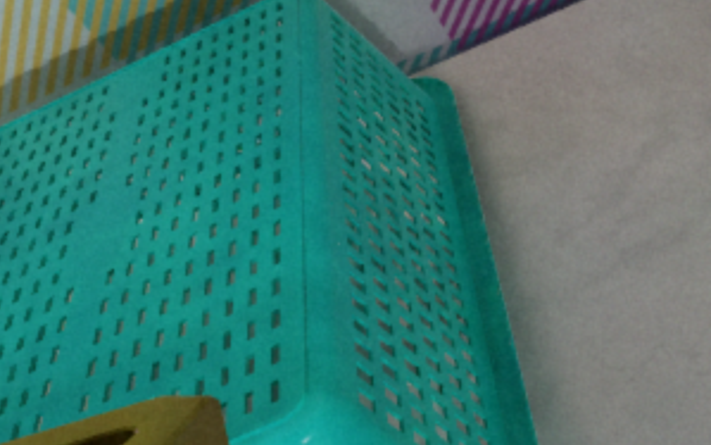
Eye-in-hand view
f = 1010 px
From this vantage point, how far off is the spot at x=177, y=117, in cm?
46.7 cm

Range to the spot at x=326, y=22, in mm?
490 mm

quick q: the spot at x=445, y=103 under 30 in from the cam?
Yep

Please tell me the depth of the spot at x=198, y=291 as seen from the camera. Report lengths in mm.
366 mm

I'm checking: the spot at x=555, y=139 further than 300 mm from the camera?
Yep

